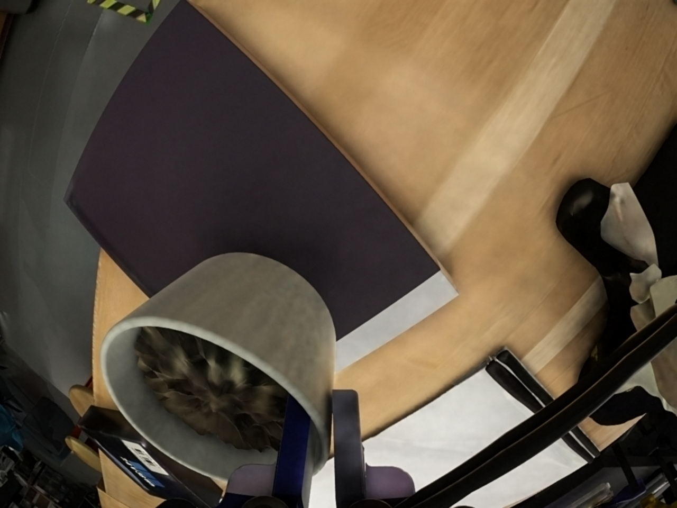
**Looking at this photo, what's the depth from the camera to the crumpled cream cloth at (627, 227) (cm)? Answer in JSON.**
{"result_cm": 12.2}

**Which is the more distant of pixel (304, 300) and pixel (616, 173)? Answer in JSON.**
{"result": "pixel (616, 173)"}

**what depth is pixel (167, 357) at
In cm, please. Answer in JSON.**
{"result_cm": 9.6}

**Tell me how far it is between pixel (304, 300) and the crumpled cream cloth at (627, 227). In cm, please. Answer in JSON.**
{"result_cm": 16.8}

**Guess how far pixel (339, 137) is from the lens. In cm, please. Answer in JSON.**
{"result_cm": 15.3}

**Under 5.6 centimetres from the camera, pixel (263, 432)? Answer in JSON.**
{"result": false}

